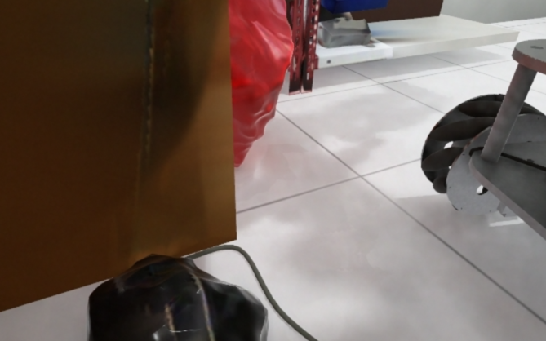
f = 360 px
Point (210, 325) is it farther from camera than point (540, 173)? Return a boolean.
false
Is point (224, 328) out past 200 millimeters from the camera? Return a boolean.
true
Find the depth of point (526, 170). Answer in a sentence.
Point (526, 170) is at a depth of 452 millimeters.
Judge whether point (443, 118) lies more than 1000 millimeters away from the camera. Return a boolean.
false
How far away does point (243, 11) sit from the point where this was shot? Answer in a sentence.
The camera is separated from point (243, 11) by 557 millimeters.
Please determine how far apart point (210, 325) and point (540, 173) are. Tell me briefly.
Straight-line distance, point (210, 325) to point (540, 173): 420 millimeters.
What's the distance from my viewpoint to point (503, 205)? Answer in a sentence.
The estimated depth of point (503, 205) from the camera is 507 millimeters.
